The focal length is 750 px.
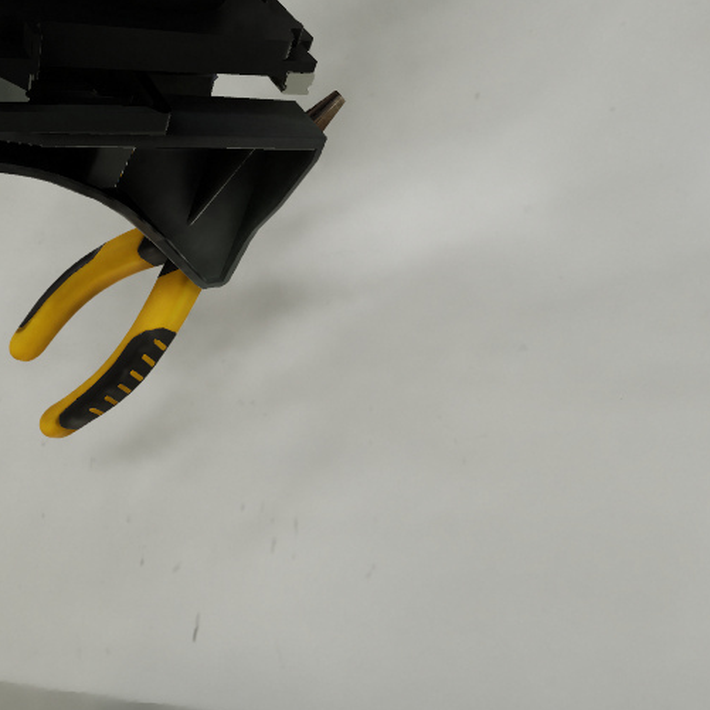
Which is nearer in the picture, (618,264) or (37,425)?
(618,264)

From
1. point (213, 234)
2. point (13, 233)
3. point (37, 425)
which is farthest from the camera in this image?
point (13, 233)

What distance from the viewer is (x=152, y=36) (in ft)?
0.552

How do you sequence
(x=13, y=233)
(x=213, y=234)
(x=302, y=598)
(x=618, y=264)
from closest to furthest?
(x=213, y=234)
(x=618, y=264)
(x=302, y=598)
(x=13, y=233)

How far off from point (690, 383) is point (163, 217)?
7.63 inches

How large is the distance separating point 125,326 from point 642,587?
27.3 cm

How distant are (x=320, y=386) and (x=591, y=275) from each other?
12.4 cm

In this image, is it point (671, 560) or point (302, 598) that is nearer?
point (671, 560)

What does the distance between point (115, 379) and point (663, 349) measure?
20.2cm

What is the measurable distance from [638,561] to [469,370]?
0.094 metres

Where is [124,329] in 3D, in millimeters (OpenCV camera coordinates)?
(-123, -14, 395)

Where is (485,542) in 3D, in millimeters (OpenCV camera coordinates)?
(50, 71, 292)

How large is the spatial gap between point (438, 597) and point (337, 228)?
0.554 ft

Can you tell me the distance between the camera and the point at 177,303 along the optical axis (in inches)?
10.65

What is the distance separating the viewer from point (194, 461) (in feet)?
1.169

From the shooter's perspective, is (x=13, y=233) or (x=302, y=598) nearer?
(x=302, y=598)

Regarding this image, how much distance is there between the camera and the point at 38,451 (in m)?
0.399

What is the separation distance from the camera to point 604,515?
0.277 m

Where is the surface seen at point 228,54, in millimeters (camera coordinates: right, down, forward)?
(-32, -75, 183)

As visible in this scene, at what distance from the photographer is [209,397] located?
361mm

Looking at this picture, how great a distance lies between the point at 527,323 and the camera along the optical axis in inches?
11.99

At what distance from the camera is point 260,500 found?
337mm

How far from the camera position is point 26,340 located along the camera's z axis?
0.296 metres
